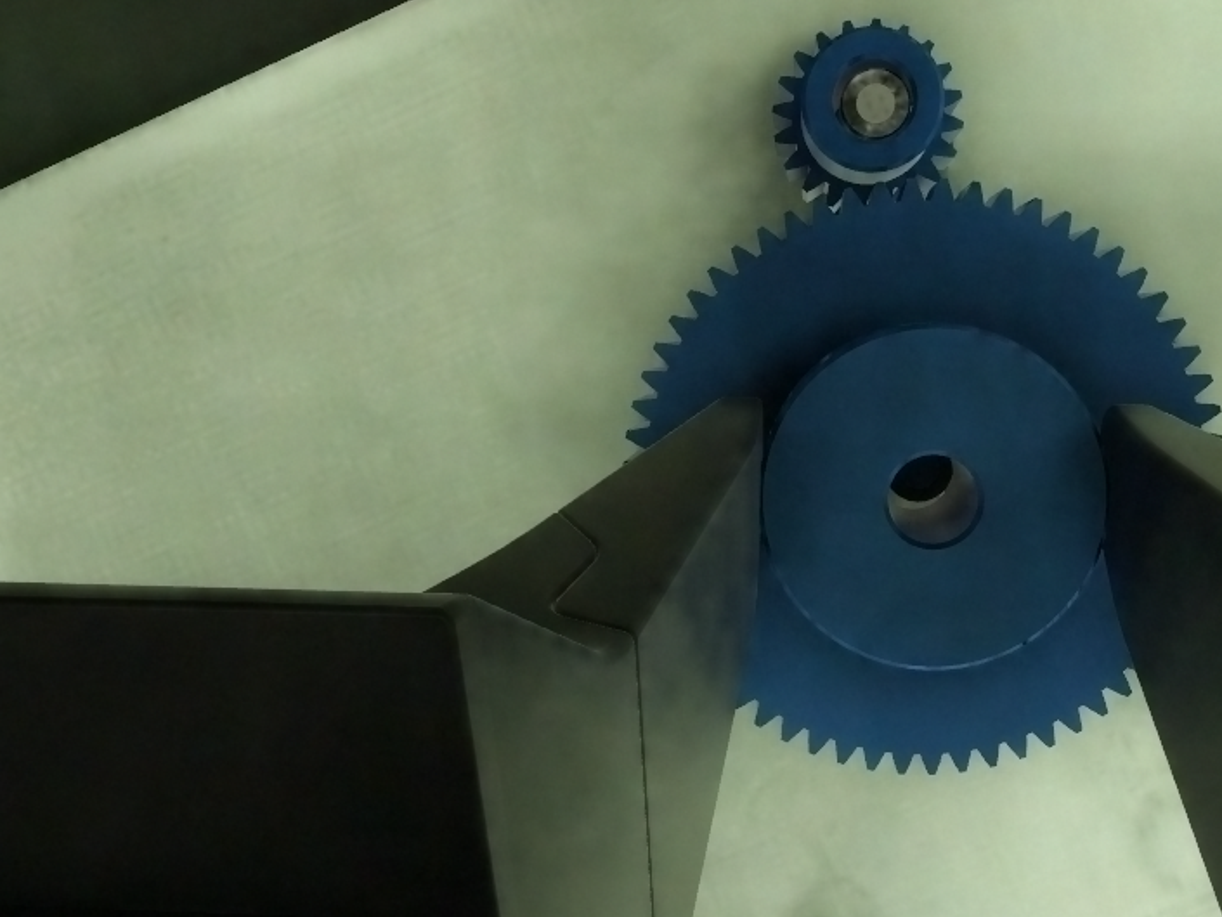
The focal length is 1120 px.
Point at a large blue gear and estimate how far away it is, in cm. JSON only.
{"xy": [1009, 403], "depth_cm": 10.5}
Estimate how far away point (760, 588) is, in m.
0.118
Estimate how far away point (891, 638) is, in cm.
10.7
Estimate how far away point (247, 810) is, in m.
0.042
